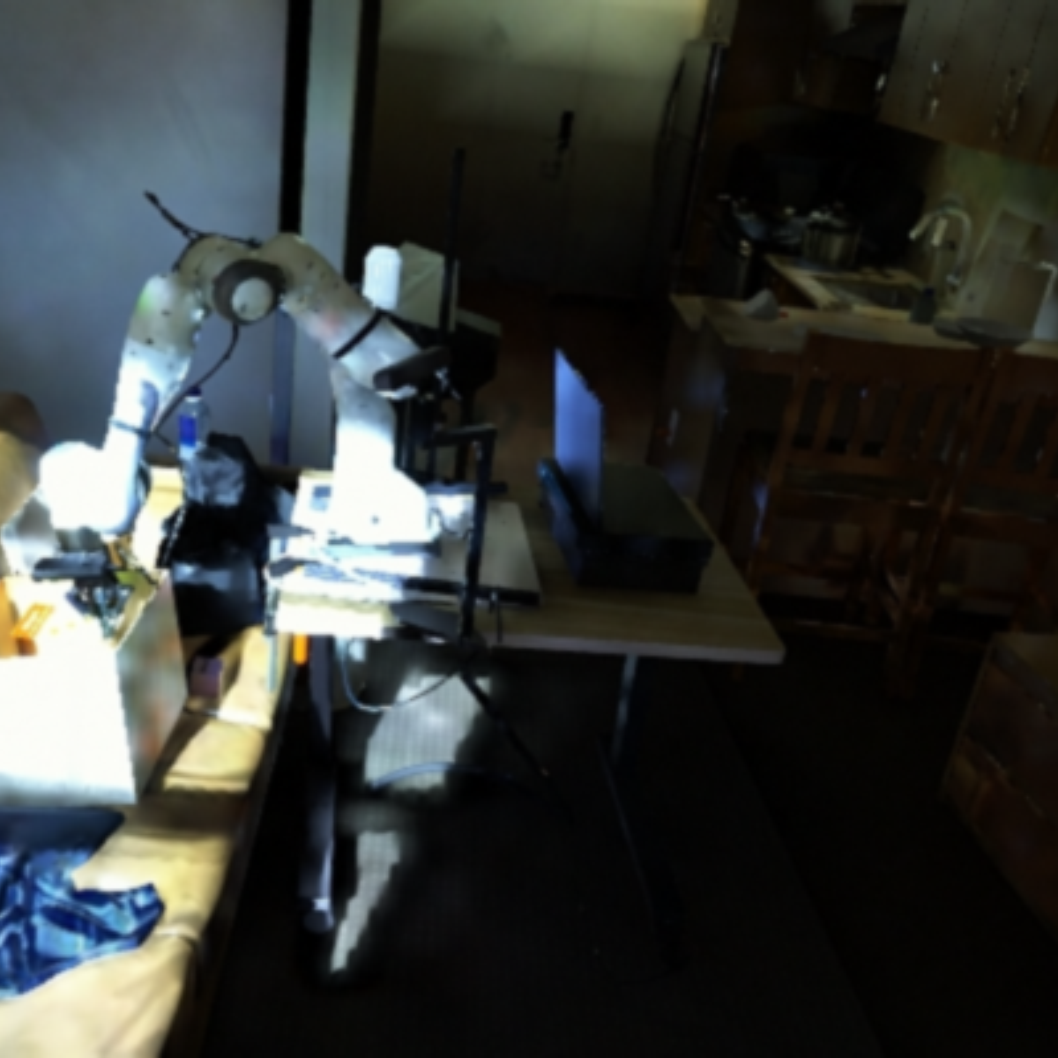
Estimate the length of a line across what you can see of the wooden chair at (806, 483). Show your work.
Physical span ~ 59.6 cm
Opposite edges: (735, 462), (938, 522)
Span in pixels = sqrt((938 - 735)**2 + (522 - 462)**2) = 212 px
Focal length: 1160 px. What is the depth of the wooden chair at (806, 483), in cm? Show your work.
Depth = focal length * physical span / span in pixels = 1160 * 59.6 / 212 = 326.1 cm
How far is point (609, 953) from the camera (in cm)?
233.5
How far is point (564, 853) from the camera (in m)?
2.599
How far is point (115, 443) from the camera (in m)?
1.840
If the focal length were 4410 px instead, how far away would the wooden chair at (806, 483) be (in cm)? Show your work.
Depth = focal length * physical span / span in pixels = 4410 * 59.6 / 212 = 1239.8 cm
